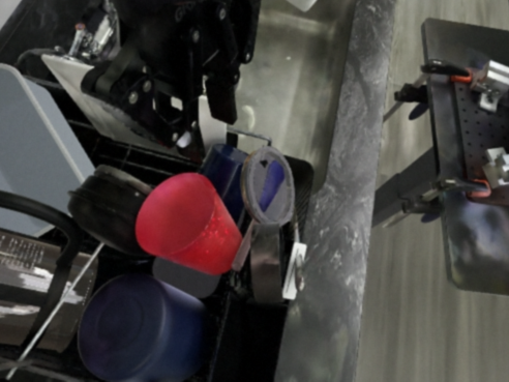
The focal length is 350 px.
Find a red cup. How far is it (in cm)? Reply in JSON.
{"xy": [177, 217], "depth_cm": 34.6}
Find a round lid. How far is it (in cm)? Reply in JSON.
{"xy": [274, 196], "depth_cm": 38.9}
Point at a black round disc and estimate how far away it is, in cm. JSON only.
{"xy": [93, 208], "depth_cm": 30.7}
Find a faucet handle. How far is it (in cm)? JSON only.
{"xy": [80, 34], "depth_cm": 57.2}
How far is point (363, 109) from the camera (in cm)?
64.7
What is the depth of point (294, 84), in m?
0.832
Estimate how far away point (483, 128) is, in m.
0.687
